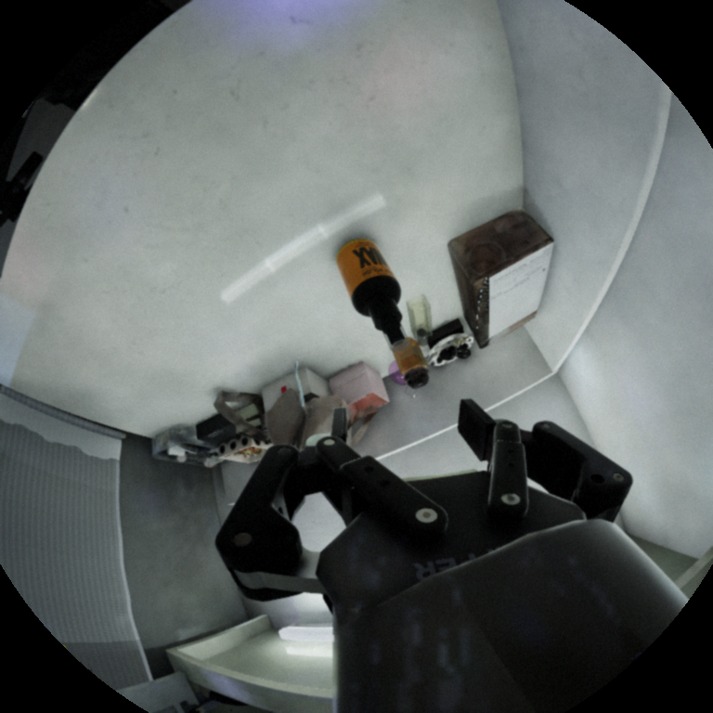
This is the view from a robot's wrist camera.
What depth does the camera see the gray cloth bag located at x=283, y=423 at? Answer in centimetres. Answer in JSON. -> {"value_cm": 40.0}
Need depth of the small pale bottle located at x=423, y=319 from the camera. Answer in centimetres. Answer in JSON. -> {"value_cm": 41.2}
What's the distance to the surface at x=201, y=469 from the camera position? Answer in centimetres. Answer in JSON. -> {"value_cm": 66.2}
Estimate depth: the dark brown box located at x=495, y=249. Answer in centimetres. Answer in JSON. -> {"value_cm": 28.6}
What is the distance between the camera and the surface at x=295, y=421? Answer in centimetres. Answer in JSON. -> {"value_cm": 39.6}
what depth is the orange spray bottle located at x=356, y=269 at
Answer in centimetres. Answer in JSON. -> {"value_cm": 25.8}
In terms of distance from the camera, does the surface at x=436, y=329 exceed the white printed paper located at x=529, y=279? Answer in JSON. -> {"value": true}
please estimate depth for the surface at x=287, y=187
Answer in centimetres. Answer in JSON. -> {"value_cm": 21.3}
